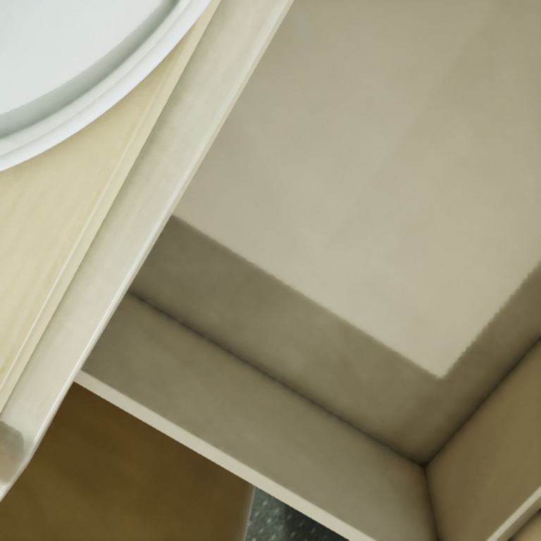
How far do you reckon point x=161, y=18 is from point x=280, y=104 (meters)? 0.187
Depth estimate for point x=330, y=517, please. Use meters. 0.316
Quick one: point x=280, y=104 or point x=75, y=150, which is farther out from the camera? point x=280, y=104
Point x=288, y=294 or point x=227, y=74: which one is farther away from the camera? point x=288, y=294
